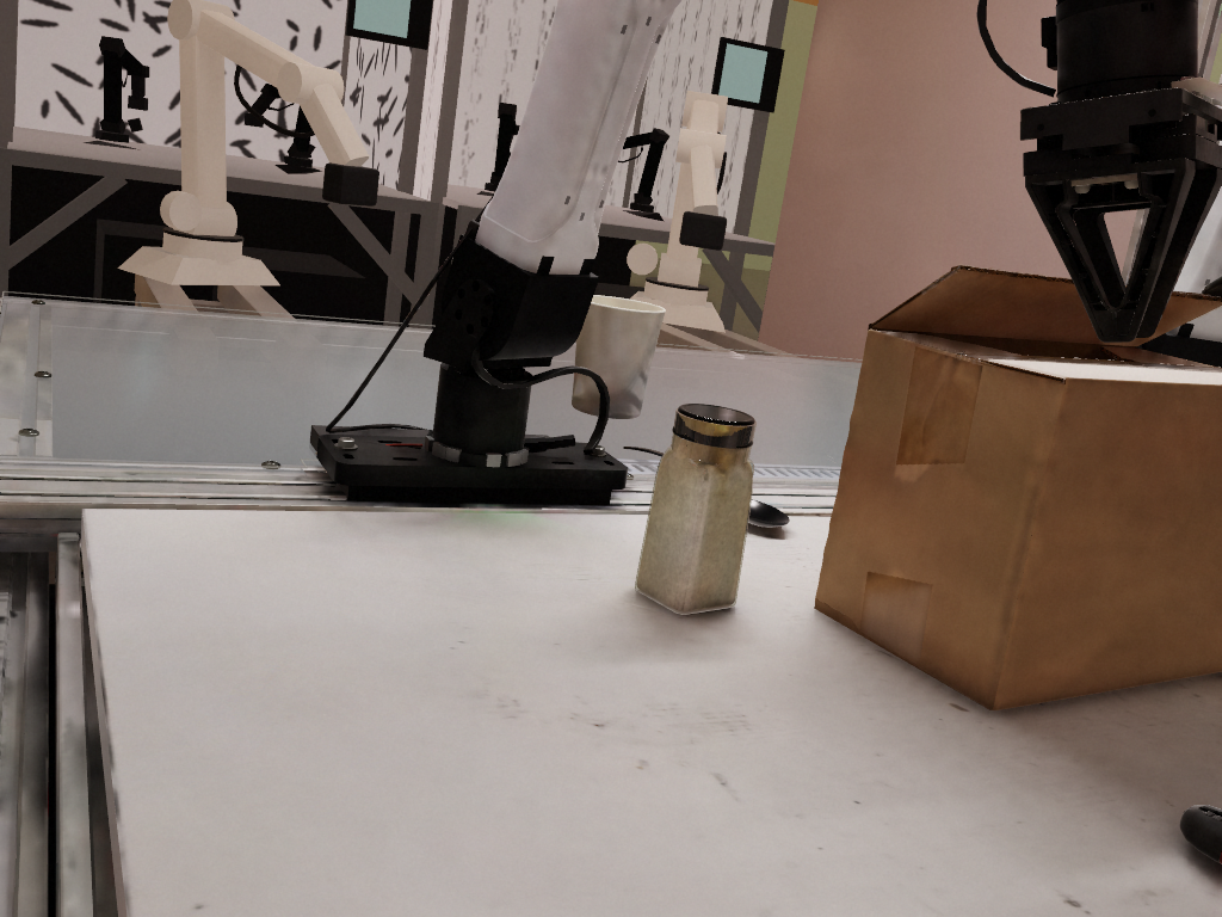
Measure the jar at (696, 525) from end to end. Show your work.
Physical size ≈ 10.3 cm
Opposite edges: (682, 614), (713, 424)
Size in the image = √((713 − 682)² + (614 − 424)²) = 193 px
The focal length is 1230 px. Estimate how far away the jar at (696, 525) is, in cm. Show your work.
Distance from the camera = focal length × physical size ÷ size in the image = 1230 × 10.3 ÷ 193 = 65.6 cm
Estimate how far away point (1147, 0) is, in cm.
51.4
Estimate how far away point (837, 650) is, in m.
0.635
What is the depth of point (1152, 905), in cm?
43.8
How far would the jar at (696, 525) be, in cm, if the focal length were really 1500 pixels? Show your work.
Distance from the camera = focal length × physical size ÷ size in the image = 1500 × 10.3 ÷ 193 = 80.1 cm
